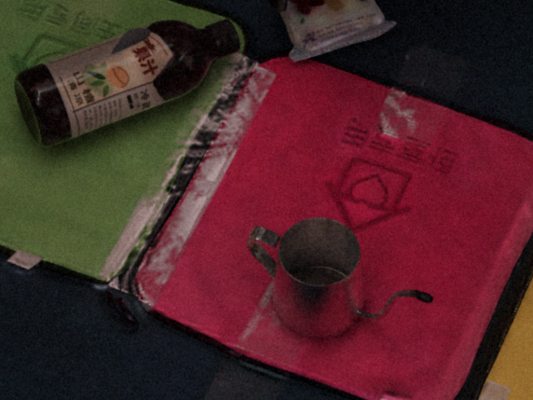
Report the longest visible dimension of the dark juice bottle at (183, 62).
Answer: 0.17 metres
Find the true width of the dark juice bottle at (183, 62).
Answer: 0.07 metres
how far between the dark juice bottle at (183, 62) and the steel pitcher at (324, 247)
Answer: 0.21 metres
